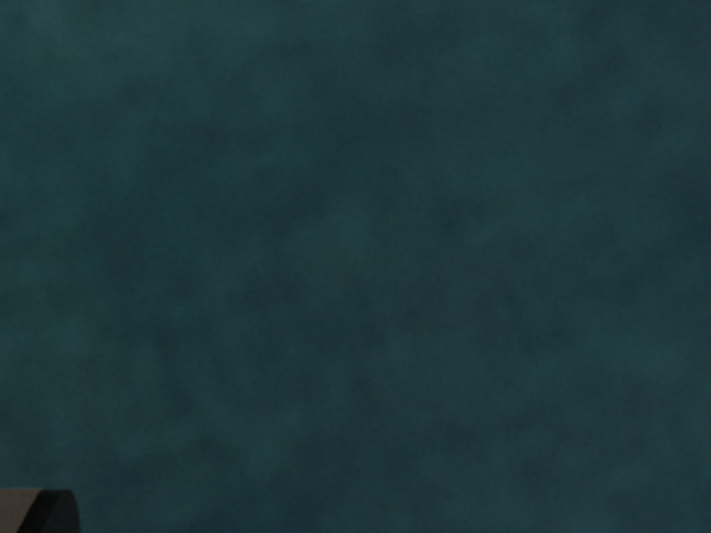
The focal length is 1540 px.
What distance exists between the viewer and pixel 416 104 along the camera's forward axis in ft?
1.02

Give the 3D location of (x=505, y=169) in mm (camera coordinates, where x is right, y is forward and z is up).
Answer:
(31, 313, 20)

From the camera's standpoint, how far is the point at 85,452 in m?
0.34

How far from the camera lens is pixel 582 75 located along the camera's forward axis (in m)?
0.31

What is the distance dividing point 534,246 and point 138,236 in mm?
82

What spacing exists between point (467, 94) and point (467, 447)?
7.8 centimetres

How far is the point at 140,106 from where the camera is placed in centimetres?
31.3

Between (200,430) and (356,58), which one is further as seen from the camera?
(200,430)

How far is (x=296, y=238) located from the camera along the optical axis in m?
0.32

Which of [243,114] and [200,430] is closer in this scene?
[243,114]

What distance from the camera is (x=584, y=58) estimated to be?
0.30 meters

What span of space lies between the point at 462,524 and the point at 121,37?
128 millimetres

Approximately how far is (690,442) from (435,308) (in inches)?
2.47

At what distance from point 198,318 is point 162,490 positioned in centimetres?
4.1

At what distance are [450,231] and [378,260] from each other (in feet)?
0.05

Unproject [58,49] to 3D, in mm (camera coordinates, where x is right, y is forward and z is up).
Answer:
(-59, 310, 44)

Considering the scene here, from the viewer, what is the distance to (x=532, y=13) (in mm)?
302

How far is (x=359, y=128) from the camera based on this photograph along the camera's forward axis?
0.31 m

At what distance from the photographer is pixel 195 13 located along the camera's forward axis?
30.6cm

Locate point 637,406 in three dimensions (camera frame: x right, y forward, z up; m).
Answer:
(0.060, 0.329, -0.030)
